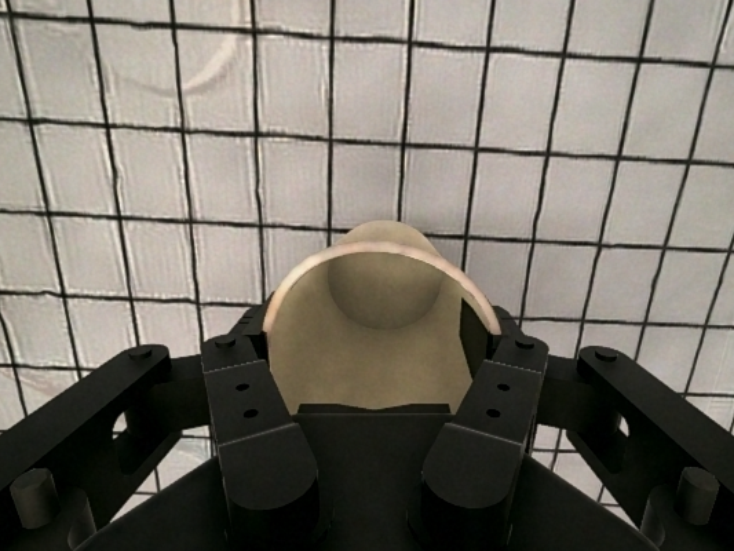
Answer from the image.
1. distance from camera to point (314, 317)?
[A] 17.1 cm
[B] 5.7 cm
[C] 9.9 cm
[A] 17.1 cm
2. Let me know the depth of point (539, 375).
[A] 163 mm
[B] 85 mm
[B] 85 mm
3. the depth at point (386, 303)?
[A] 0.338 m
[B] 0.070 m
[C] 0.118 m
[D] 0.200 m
[D] 0.200 m
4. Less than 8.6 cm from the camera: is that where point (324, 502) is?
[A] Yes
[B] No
[A] Yes
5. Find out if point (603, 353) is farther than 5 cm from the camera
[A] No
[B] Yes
[B] Yes
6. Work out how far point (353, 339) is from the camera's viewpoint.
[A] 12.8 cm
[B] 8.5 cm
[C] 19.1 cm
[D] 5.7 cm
[C] 19.1 cm
